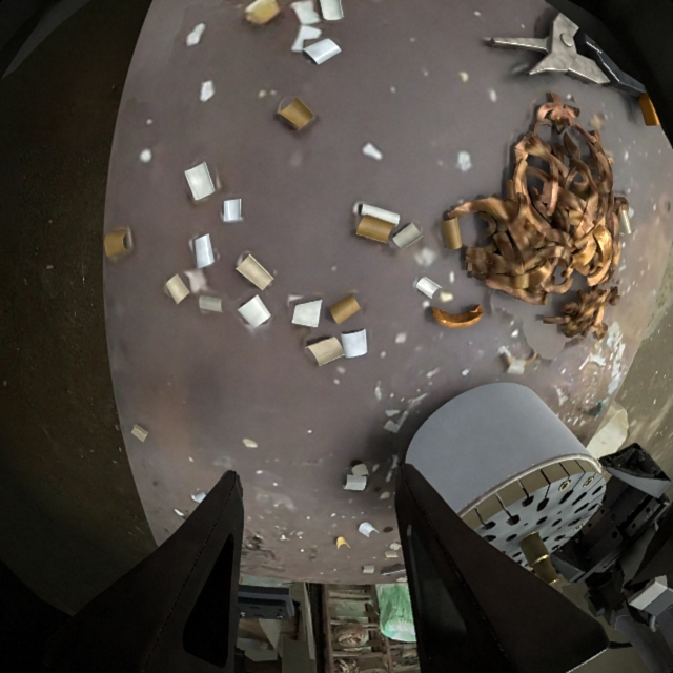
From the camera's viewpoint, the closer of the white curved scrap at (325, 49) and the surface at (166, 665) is the surface at (166, 665).
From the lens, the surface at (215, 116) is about 5.7 inches away.
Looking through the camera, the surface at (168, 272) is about 7.1 inches away.
